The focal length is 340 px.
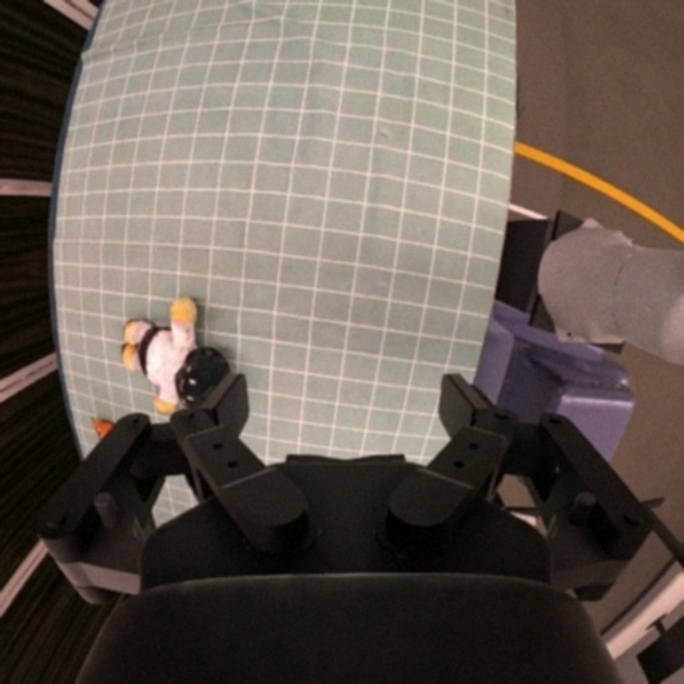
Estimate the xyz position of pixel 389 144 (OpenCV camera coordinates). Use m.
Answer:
(0.059, -0.243, 0.366)

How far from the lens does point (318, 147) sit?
14.53 inches

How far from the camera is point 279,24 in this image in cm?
30.9

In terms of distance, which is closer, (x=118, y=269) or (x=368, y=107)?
(x=368, y=107)

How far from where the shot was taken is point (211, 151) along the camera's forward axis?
0.370 metres

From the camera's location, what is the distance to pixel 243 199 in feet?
1.278

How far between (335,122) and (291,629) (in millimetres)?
450

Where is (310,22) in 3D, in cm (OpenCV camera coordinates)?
(-4.2, -43.2, 31.0)

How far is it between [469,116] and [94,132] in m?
0.550

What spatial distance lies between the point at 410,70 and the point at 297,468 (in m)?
0.470

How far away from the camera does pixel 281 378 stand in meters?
0.458

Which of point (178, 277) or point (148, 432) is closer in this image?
point (148, 432)

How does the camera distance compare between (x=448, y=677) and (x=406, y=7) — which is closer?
(x=448, y=677)

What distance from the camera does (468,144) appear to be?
0.361 m

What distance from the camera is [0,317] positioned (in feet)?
1.916

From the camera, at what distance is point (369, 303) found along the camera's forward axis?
0.426m

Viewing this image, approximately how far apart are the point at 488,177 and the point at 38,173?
124.7cm

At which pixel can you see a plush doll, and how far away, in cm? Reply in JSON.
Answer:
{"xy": [158, 354], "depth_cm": 39.8}
